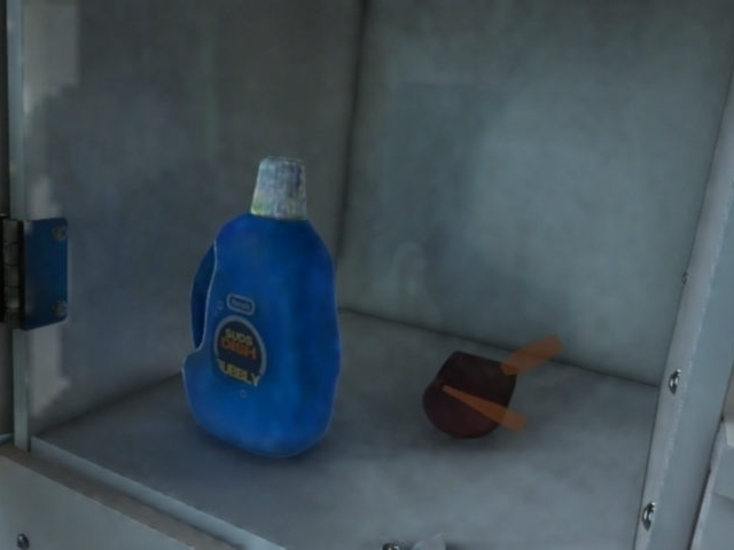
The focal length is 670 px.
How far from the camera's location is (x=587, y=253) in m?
0.434

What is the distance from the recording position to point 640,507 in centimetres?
28.4

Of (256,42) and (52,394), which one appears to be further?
(256,42)

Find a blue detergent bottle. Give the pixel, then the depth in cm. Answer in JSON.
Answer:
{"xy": [280, 352], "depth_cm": 27.0}

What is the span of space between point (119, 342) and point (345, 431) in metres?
0.118

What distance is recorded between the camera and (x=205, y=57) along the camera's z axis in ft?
1.099

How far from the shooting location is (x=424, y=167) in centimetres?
47.2

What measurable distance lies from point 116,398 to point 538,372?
0.838 ft

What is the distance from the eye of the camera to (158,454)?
0.279 meters

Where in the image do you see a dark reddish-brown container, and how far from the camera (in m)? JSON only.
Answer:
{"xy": [451, 407], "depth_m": 0.310}

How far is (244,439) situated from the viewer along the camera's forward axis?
284 mm

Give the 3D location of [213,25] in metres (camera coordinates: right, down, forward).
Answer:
(-0.078, -0.127, 0.336)

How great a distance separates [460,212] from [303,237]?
0.213 meters

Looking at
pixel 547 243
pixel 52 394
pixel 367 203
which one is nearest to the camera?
pixel 52 394

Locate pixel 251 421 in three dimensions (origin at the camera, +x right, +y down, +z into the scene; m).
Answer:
(-0.049, 0.062, 0.280)

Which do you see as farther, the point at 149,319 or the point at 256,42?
the point at 256,42

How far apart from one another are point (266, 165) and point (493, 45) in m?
0.230

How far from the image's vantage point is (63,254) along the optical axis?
27.8cm

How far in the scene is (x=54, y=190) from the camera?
0.881 ft
